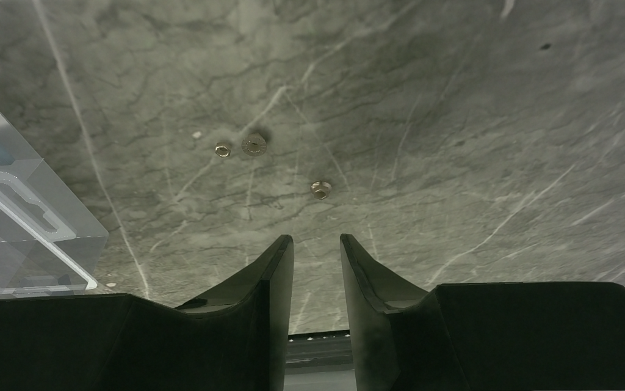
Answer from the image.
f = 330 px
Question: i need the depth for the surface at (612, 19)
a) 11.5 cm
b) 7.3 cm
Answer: a

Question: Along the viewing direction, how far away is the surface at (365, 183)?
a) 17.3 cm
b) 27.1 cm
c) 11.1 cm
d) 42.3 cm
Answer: a

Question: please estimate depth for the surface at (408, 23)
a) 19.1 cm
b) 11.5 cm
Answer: b

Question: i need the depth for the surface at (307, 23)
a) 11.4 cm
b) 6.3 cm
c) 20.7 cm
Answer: a

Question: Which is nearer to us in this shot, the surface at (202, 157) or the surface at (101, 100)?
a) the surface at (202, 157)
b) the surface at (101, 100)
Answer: b

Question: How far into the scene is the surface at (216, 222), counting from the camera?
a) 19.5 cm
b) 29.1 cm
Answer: a

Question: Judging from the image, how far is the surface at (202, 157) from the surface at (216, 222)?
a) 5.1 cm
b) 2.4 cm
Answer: a

